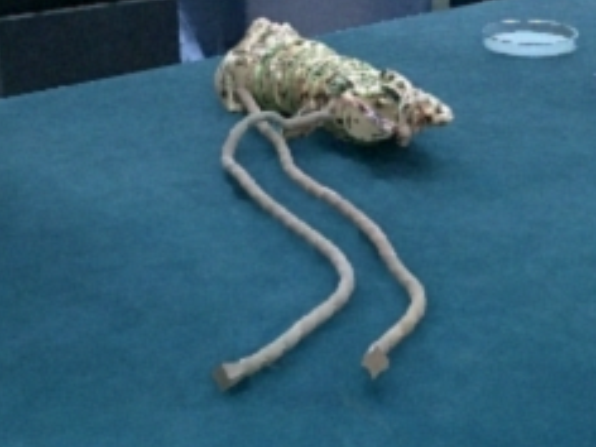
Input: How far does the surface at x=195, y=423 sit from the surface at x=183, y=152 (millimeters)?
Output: 260 millimeters
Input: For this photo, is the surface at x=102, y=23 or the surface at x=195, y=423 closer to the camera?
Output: the surface at x=195, y=423
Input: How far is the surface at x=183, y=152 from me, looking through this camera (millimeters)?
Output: 661 millimeters
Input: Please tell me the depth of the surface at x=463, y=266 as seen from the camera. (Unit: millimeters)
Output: 529 millimeters
